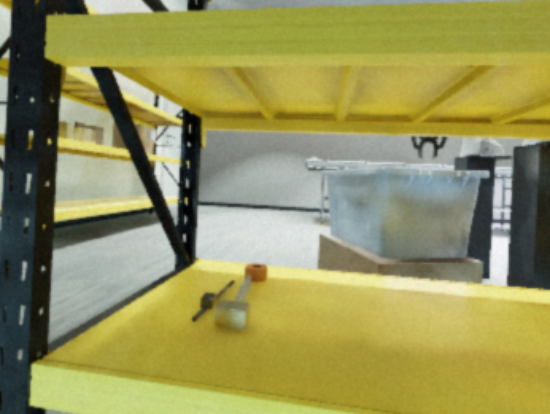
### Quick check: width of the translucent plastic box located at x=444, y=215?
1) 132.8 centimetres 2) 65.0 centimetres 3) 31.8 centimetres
3

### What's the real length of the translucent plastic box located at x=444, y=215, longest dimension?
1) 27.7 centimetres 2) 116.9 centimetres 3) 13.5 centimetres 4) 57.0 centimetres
4

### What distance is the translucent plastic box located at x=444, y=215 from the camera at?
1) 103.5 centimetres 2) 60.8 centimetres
1

